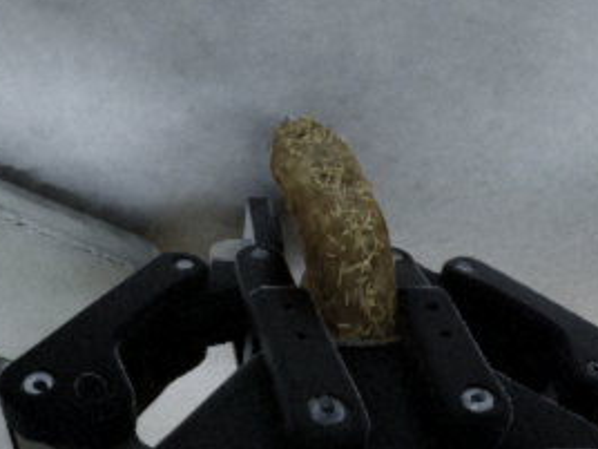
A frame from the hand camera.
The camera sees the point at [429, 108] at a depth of 14.4 centimeters.
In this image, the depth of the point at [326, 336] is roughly 9.0 centimeters.
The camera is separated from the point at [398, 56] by 13.0 centimeters.
